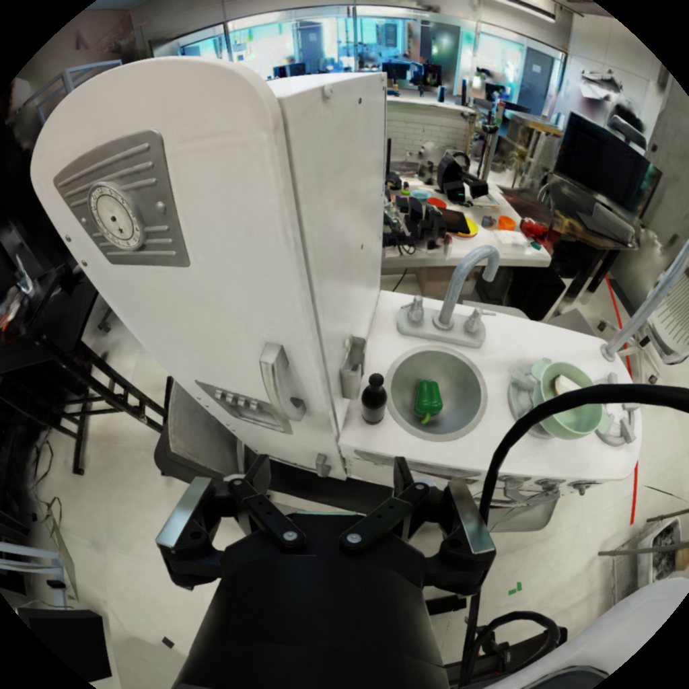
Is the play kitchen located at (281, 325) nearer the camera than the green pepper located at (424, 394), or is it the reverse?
The play kitchen
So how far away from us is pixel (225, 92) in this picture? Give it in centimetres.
7.4 cm
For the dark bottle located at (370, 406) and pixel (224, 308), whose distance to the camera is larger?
The dark bottle located at (370, 406)
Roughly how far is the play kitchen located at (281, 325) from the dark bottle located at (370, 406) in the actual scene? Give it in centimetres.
19.1 cm
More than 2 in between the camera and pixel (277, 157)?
Yes
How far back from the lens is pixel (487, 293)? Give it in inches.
61.4 in
